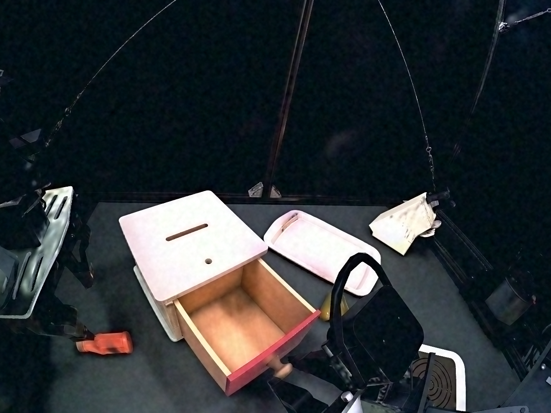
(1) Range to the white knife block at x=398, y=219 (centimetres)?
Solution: 47.7 centimeters
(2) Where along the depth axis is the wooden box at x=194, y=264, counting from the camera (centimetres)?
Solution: 25.1 centimeters
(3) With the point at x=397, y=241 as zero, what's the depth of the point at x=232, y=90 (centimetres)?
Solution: -8.0 centimeters
